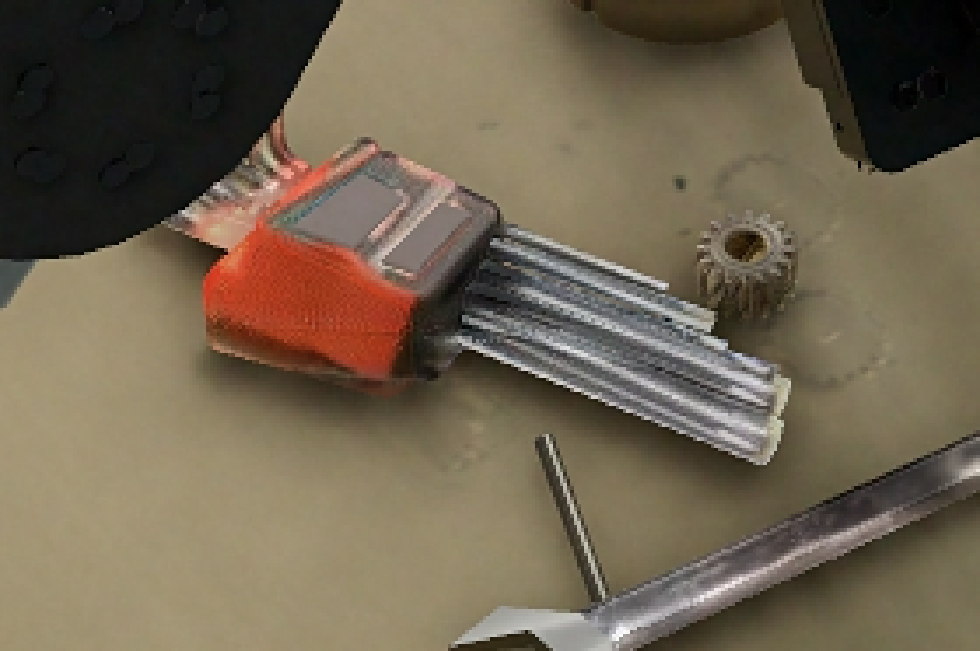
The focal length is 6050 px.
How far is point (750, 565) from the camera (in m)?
1.188
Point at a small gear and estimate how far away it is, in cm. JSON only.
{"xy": [754, 264], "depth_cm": 123.0}
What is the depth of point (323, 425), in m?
1.225
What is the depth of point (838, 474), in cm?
121.1
